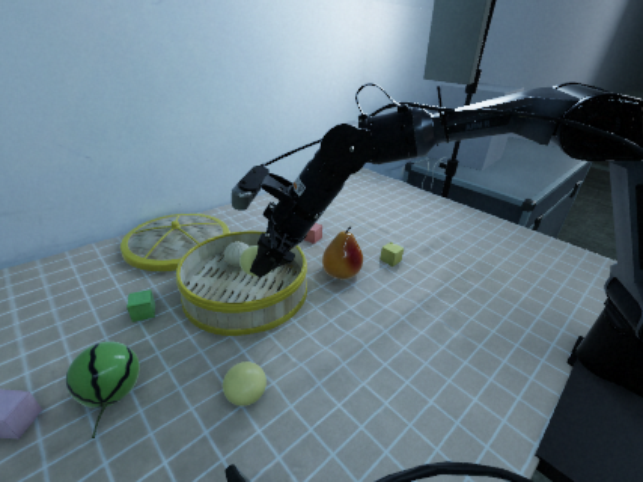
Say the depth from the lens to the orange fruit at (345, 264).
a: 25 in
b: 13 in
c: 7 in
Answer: a
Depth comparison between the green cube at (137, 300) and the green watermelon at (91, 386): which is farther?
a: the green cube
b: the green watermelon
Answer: a
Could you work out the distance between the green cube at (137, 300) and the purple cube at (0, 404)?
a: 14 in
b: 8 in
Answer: b
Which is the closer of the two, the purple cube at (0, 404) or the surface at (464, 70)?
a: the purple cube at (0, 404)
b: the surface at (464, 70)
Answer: a
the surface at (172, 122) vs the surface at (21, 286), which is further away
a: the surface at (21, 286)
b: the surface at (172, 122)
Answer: b
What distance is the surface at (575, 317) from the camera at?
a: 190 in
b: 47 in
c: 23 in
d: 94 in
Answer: c
